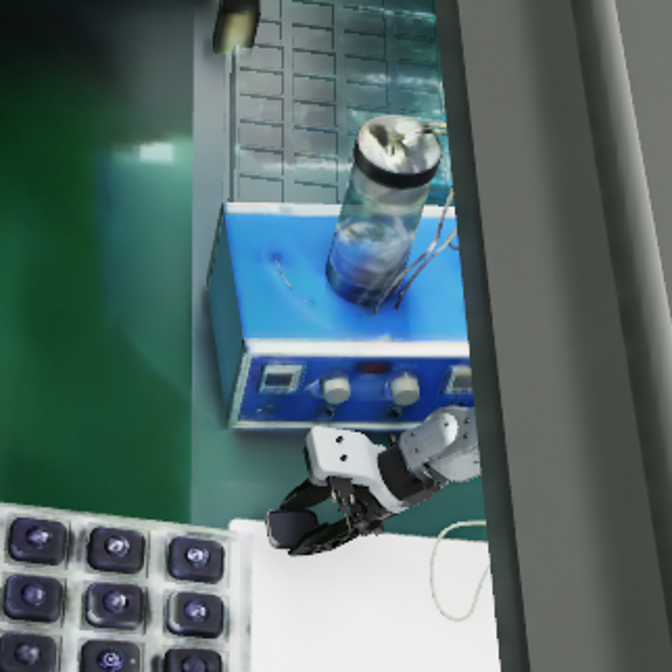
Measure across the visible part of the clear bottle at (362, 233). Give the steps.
Actual size ≈ 7.4 cm
Edge pixels: (336, 226), (412, 247)
Size in the image = √((412 − 336)² + (247 − 226)²) = 79 px
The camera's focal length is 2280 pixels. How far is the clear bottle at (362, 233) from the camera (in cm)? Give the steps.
Depth = focal length × actual size ÷ size in the image = 2280 × 7.4 ÷ 79 = 213.6 cm
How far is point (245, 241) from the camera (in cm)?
221.8
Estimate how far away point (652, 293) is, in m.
1.293
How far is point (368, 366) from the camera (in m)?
2.155
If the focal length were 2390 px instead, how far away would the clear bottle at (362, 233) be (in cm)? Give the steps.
Depth = focal length × actual size ÷ size in the image = 2390 × 7.4 ÷ 79 = 223.9 cm
